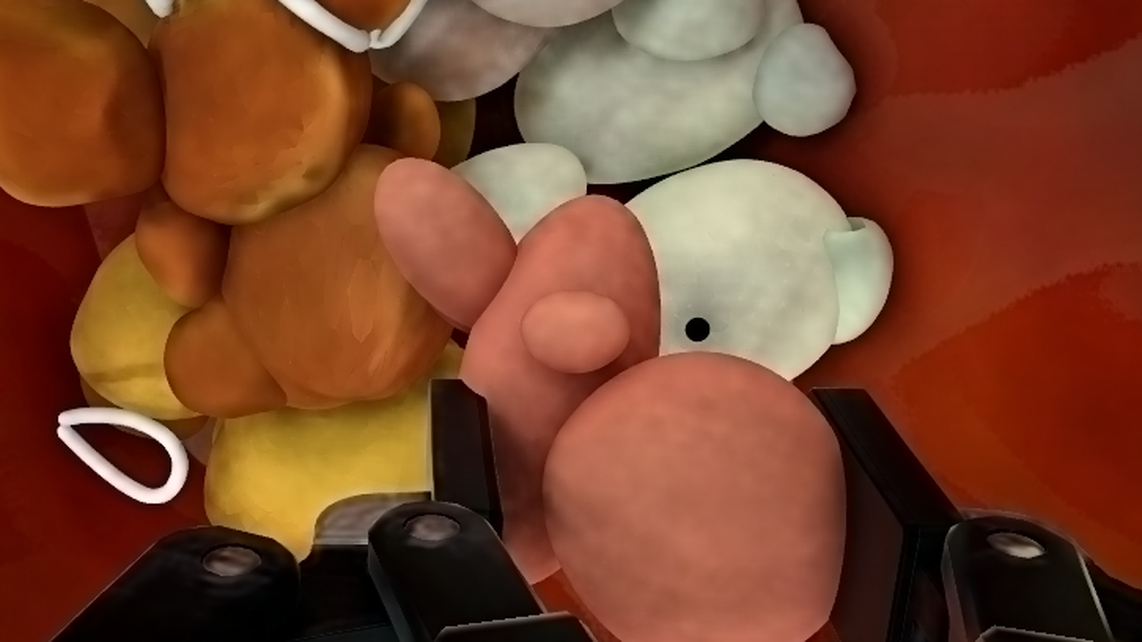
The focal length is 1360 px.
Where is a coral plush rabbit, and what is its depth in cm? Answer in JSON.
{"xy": [711, 498], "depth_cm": 14.4}
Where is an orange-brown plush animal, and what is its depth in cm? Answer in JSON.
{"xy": [266, 136], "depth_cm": 18.0}
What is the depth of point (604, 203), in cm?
16.9
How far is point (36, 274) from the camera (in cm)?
23.5
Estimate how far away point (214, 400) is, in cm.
19.2
